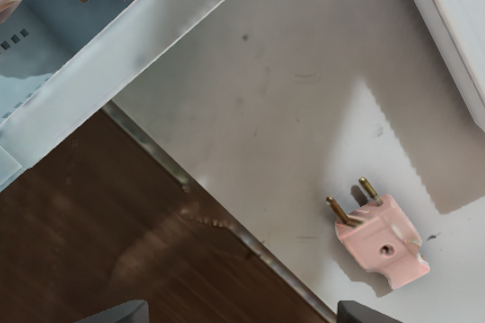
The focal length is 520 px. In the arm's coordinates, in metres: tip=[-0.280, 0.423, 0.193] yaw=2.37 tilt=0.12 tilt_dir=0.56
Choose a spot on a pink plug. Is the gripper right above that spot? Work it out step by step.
Pink plug: at (395, 244)
Where the gripper would land: (259, 133)
Error right in the image ≈ 0.066 m
Error up in the image ≈ -0.051 m
Image right, in the arm's axes = (cos(yaw), sin(yaw)) = (cos(2.37), sin(2.37)) = (-0.717, 0.697)
Image up, in the arm's axes = (-sin(yaw), cos(yaw)) = (-0.697, -0.717)
Move = error right × image right + error up × image up = 0.066 × (-0.717, 0.697) + (-0.051) × (-0.697, -0.717) = (-0.012, 0.083) m
Goal = tip + move = (-0.280, 0.423) + (-0.012, 0.083) = (-0.292, 0.506) m
Length of the move = √((-0.012)² + 0.083²) = 0.084 m
Lined up (within 0.02 m)? 0.084 ≥ 0.02, so no
